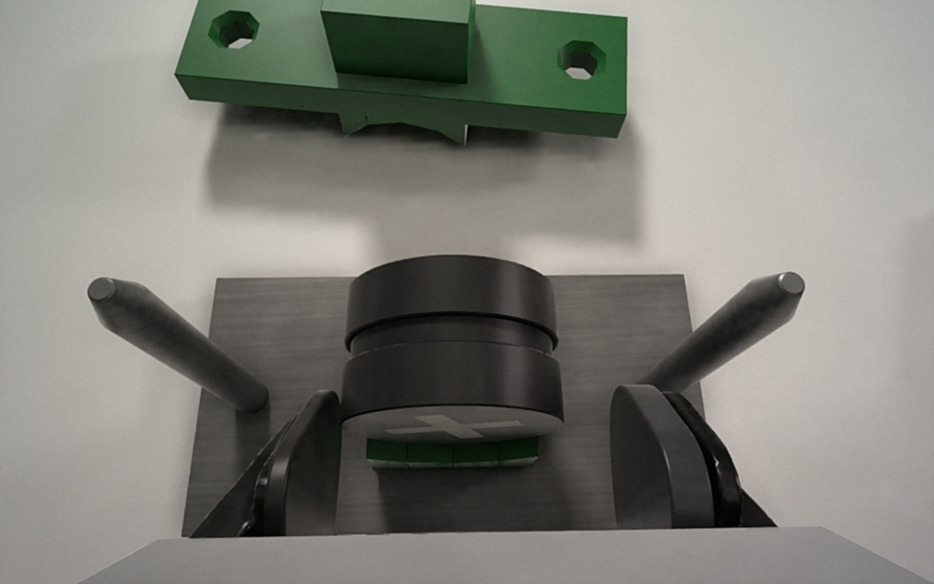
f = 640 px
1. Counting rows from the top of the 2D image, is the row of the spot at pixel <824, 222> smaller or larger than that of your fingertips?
The row number is smaller for the spot at pixel <824, 222>.
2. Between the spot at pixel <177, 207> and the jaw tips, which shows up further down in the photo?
The jaw tips are further down in the photo.
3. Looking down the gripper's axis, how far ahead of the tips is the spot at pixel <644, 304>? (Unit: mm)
Around 42 mm to go.
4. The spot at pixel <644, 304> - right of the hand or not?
Yes.
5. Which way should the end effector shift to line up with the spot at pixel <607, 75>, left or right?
For the spot at pixel <607, 75>, it's right.
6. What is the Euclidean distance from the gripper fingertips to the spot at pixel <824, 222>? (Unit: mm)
Something like 134 mm.
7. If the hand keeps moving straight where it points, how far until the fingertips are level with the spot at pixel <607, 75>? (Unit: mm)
It's 91 mm.
